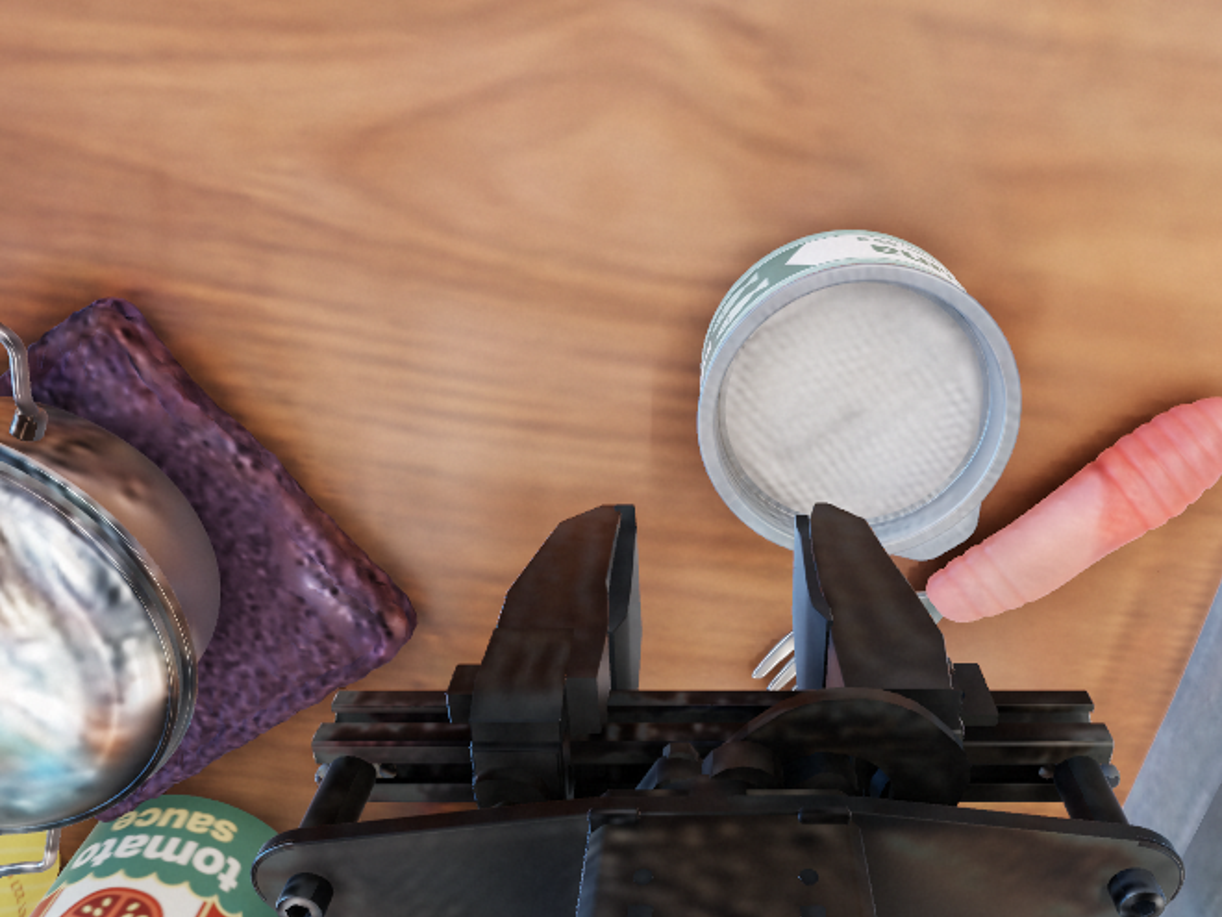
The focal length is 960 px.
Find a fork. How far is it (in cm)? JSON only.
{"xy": [1028, 554], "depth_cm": 22.4}
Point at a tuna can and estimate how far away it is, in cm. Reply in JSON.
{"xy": [880, 421], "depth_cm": 20.3}
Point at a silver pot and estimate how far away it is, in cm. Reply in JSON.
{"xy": [184, 580], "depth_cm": 21.4}
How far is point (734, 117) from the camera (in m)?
0.198
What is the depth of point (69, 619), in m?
0.190
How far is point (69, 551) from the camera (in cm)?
18.8
